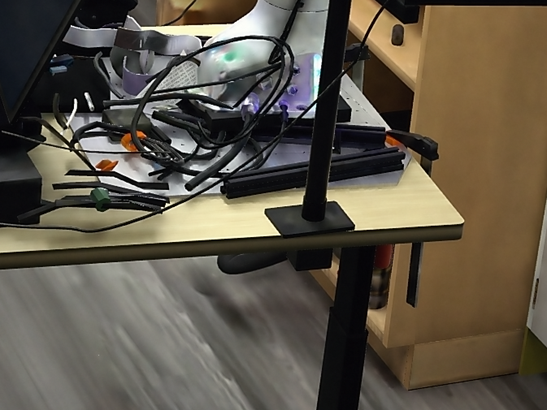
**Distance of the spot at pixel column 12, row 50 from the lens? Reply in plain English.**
In this image, the depth of the spot at pixel column 12, row 50 is roughly 2.97 m.

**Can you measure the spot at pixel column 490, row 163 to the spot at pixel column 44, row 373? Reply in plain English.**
The vector from the spot at pixel column 490, row 163 to the spot at pixel column 44, row 373 has a length of 0.91 m.

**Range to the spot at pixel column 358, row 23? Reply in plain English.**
From the viewpoint of this photo, the spot at pixel column 358, row 23 is 4.26 m away.

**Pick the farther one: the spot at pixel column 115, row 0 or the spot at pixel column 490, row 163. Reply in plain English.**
Comparing the spot at pixel column 115, row 0 with the spot at pixel column 490, row 163, the object at greater depth is the spot at pixel column 490, row 163.

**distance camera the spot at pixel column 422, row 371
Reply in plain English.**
The picture puts the spot at pixel column 422, row 371 at a depth of 4.34 m.

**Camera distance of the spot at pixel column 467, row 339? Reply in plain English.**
Looking through the camera, the spot at pixel column 467, row 339 is about 4.35 m away.

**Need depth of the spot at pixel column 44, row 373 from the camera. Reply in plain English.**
Relative to the camera, the spot at pixel column 44, row 373 sits at a depth of 4.29 m.

